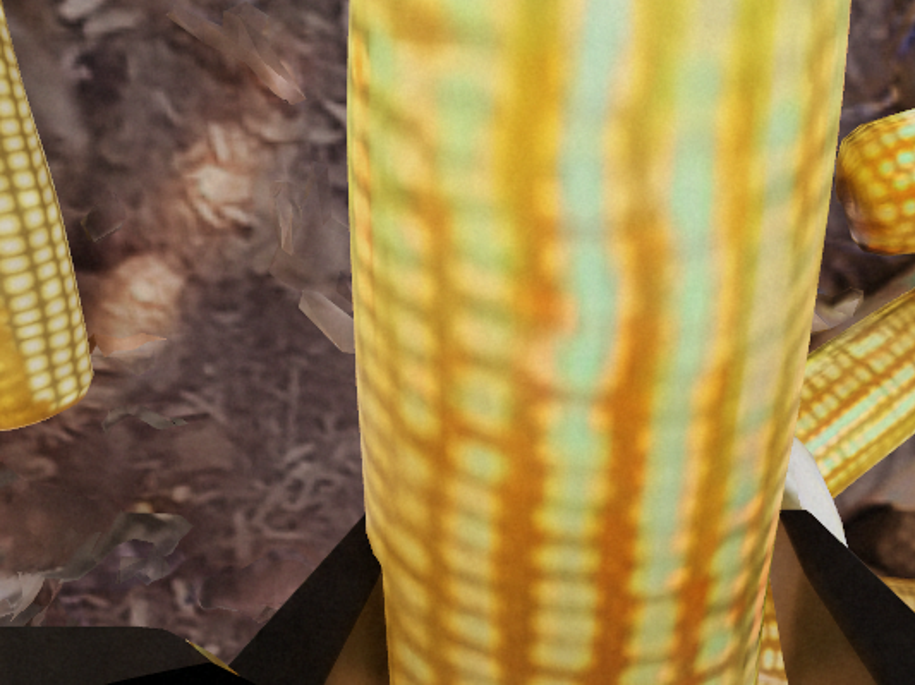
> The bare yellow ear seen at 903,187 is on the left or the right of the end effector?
right
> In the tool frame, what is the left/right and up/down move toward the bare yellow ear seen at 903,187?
0.123 m to the right; 0.037 m down.
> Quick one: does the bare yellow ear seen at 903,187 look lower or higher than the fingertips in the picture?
Higher.
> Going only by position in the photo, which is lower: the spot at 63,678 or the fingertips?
The spot at 63,678.
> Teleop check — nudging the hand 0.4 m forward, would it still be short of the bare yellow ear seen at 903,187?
Nope.
